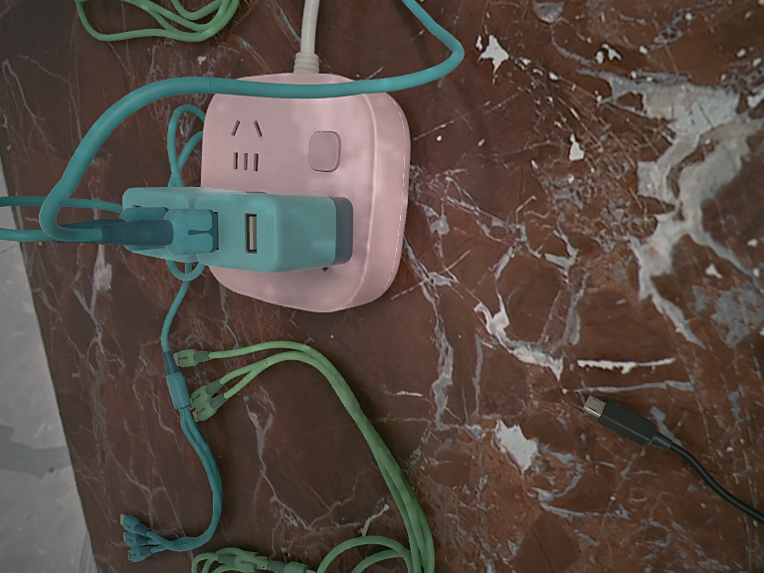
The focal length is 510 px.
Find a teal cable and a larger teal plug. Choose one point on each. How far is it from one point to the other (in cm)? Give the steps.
Teal cable: at (70, 177), depth ~ 11.2 cm
Larger teal plug: at (224, 240), depth ~ 17.5 cm
Offset across the image ~ 1.7 cm
Depth offset = 17.5 - 11.2 = 6.3 cm
Distance = sqrt(offset across the image**2 + depth offset**2) = sqrt(1.7**2 + 6.3**2) = 6.5 cm
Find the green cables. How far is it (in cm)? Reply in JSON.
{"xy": [237, 556], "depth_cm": 30.4}
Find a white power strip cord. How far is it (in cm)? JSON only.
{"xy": [313, 5], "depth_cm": 21.4}
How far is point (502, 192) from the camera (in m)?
0.201
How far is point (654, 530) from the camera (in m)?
0.188
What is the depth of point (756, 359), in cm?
16.6
